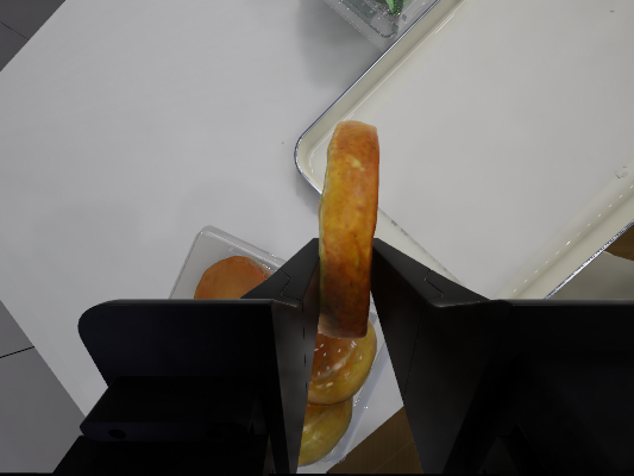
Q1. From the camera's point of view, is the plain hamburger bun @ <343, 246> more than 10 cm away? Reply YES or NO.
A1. NO

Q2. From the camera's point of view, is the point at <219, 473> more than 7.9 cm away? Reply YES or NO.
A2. NO

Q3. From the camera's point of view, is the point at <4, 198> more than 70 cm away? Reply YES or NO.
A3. NO

